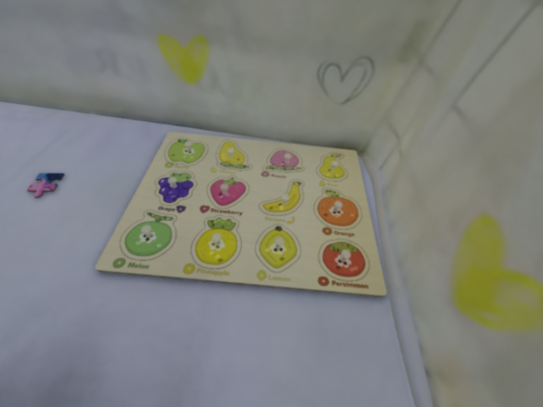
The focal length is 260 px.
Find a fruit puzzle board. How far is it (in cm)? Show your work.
Pixel: (186, 215)
Opposite edges: (130, 201), (372, 223)
Apparent size = sqrt((372 - 130)**2 + (223 - 201)**2) = 243 px
True size ~ 30.2 cm
Distance from the camera = focal length * true size / apparent size = 260 * 30.2 / 243 = 32.3 cm
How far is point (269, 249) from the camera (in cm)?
29.2
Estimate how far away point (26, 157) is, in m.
0.359
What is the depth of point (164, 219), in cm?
30.6
